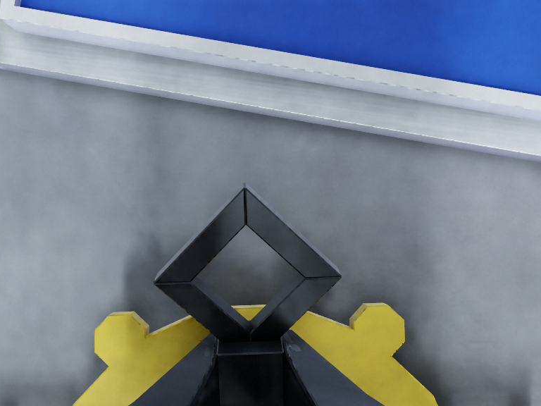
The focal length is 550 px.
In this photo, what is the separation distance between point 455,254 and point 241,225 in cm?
9.1

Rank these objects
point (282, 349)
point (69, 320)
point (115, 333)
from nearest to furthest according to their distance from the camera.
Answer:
point (282, 349), point (115, 333), point (69, 320)

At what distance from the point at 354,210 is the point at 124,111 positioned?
0.263 ft

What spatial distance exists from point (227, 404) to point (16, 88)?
0.12 meters

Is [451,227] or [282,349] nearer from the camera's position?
[282,349]

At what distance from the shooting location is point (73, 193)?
0.17 metres

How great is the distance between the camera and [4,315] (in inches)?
6.79

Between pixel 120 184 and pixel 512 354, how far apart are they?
0.14m

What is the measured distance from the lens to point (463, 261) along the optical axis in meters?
0.17

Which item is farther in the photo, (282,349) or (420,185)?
(420,185)

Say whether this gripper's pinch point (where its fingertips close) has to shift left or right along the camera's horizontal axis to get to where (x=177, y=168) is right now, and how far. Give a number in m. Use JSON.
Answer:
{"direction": "left", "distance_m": 0.025}

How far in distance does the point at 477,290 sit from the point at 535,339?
0.079ft

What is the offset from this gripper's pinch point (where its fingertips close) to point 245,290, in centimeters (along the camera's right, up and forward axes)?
(-0.3, 0.8, 4.2)

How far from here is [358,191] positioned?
174mm

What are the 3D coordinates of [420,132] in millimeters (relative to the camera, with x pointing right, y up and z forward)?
(44, 21, 162)

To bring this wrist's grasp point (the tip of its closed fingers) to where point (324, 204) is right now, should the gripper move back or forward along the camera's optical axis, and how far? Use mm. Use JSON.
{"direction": "forward", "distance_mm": 43}

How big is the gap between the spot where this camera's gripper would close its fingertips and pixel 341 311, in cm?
5.1

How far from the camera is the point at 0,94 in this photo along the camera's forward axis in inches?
6.78

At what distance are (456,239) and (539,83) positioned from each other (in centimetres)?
5.2

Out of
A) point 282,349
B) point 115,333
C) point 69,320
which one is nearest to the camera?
point 282,349

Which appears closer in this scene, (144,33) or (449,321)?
(144,33)

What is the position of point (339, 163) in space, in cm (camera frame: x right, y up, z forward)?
(2.2, 1.3, 17.4)

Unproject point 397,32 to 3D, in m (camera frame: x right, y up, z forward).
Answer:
(0.035, 0.048, 0.153)

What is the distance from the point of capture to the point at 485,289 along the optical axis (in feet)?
0.57

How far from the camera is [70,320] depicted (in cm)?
17.3

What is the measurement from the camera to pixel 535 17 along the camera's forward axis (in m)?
0.15

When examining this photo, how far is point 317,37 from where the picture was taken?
15.3 cm
